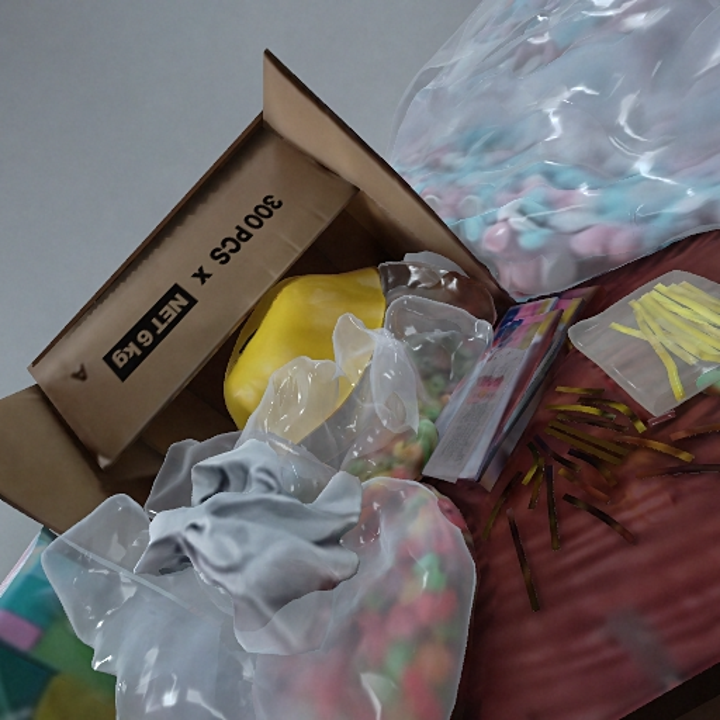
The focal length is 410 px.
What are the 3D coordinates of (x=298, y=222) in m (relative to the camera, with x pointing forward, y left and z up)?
(0.452, 0.067, 0.150)

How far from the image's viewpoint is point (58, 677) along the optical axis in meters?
0.271

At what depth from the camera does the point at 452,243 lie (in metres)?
0.400

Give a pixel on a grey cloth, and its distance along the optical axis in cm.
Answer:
[267,525], 24.7 cm

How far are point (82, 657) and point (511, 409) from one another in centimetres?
35.3

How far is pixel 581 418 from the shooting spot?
0.865ft

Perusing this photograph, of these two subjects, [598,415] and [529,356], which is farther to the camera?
[529,356]

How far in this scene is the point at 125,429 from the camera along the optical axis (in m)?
0.429

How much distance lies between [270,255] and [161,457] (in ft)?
0.985

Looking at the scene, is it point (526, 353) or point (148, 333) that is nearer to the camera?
point (526, 353)

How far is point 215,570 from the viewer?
244 mm

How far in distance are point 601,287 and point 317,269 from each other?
23.69 inches

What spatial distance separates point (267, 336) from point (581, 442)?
28.8 cm

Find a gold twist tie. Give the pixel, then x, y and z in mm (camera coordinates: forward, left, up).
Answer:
[573, 442], at (256, -132, -51)

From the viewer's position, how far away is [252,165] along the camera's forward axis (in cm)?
48.7

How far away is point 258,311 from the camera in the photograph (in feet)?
1.696

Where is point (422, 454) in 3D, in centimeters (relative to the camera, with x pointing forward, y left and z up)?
(31.5, -4.8, -7.3)

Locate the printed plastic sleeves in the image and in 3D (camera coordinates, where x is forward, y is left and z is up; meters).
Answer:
(468,416), at (0.314, -0.083, -0.043)

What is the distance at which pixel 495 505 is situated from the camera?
0.268m

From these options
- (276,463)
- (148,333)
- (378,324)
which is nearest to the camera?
(276,463)
